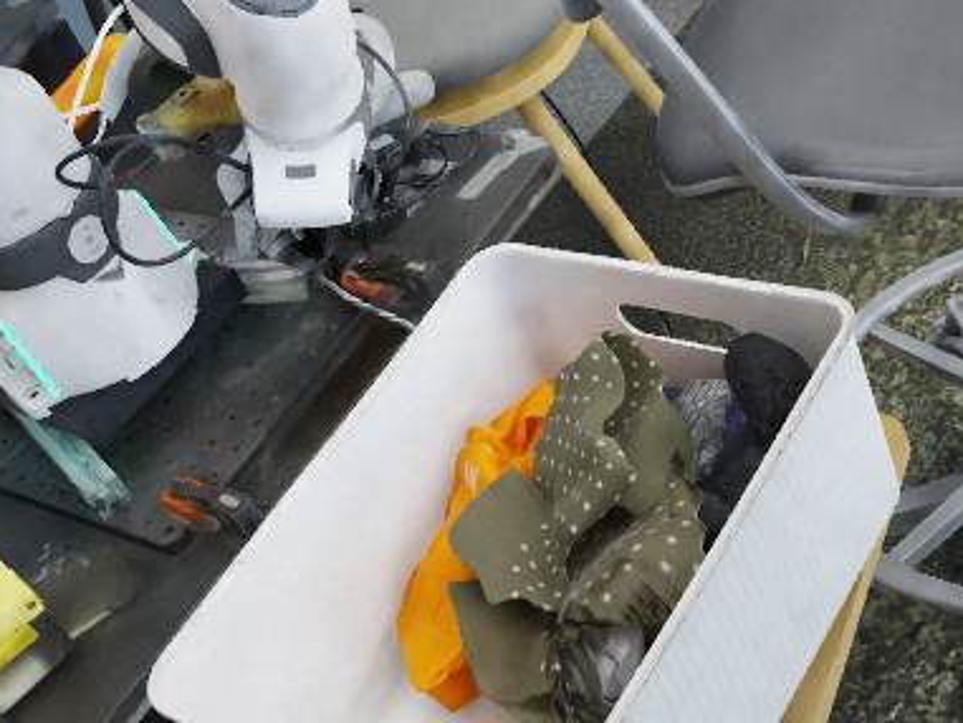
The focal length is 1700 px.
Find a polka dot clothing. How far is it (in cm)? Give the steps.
Pixel: (602, 395)
Edge pixels: (474, 573), (662, 389)
Span in the image = sqrt((662 - 474)**2 + (573 - 389)**2) = 263 px
Actual span ~ 16.1 cm
Depth = focal length * actual span / span in the image = 1700 * 16.1 / 263 = 104.1 cm
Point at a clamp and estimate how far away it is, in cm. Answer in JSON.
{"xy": [211, 499], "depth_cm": 114.7}
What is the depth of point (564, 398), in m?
1.096
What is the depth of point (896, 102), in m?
1.255
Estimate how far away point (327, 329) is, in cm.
129.6
